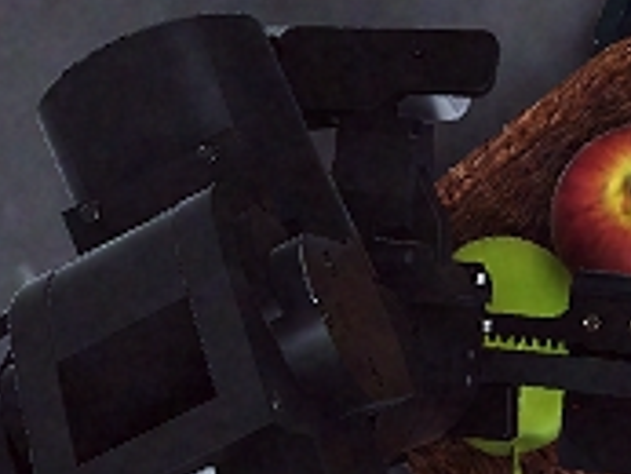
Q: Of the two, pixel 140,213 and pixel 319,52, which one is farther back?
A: pixel 319,52
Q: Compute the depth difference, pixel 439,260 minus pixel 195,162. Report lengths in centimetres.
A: 6.1
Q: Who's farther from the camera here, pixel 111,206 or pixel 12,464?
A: pixel 111,206
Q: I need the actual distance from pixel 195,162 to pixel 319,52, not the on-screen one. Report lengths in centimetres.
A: 8.7
